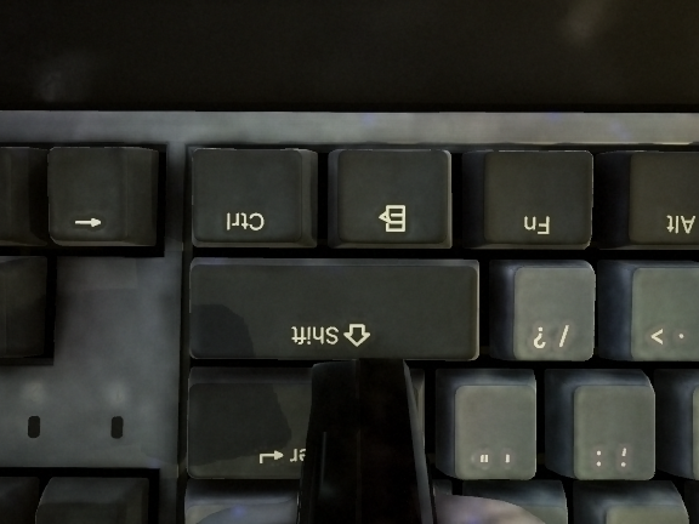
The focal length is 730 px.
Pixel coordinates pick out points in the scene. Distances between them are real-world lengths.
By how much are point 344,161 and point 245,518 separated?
65 mm

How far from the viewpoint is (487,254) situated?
13.6 centimetres

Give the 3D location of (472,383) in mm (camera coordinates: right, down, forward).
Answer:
(20, 20, 119)

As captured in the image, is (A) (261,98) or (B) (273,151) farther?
(A) (261,98)

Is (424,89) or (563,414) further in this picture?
(424,89)

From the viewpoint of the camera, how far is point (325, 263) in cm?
12.1

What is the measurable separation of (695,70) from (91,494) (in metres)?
0.138

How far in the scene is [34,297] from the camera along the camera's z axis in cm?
12.6

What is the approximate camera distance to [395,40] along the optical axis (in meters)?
0.148

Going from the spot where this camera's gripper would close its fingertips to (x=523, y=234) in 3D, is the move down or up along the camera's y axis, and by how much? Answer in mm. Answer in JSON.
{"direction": "up", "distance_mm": 26}

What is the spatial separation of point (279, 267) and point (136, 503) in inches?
1.82

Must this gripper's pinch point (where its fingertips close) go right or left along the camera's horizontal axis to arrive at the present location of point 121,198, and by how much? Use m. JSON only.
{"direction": "left", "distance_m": 0.039}

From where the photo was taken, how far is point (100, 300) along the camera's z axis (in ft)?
0.422

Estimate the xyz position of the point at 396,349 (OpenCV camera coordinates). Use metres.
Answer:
(0.008, 0.014, 0.119)

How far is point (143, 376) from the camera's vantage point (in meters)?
0.128

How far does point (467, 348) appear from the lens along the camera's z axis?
4.66 inches

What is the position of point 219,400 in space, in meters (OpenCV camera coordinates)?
(-0.021, 0.022, 0.118)

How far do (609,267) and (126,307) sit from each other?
0.084m

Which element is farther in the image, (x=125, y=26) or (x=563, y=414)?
(x=125, y=26)

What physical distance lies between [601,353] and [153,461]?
0.080m

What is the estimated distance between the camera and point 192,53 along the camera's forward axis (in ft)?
0.487

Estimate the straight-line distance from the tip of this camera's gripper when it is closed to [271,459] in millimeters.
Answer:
25

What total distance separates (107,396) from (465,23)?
0.099m

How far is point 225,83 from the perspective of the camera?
0.148 metres

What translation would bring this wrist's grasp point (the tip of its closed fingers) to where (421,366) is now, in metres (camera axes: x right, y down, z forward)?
(0.011, -0.002, 0.035)
